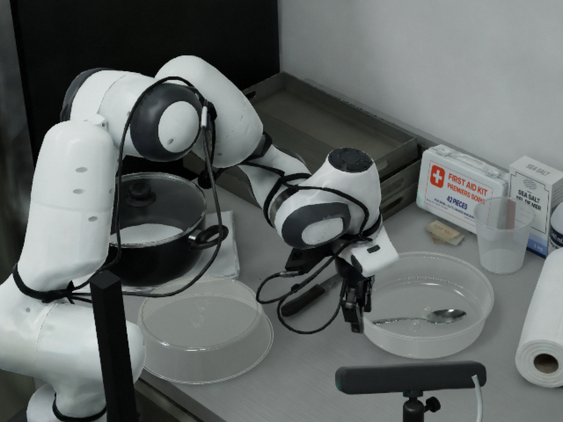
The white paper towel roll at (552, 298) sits 2.57 m from the camera.
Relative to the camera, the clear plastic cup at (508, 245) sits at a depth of 2.75 m.
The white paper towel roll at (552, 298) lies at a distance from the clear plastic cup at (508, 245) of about 0.21 m.
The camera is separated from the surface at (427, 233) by 2.91 m.
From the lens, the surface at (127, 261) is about 2.74 m away.
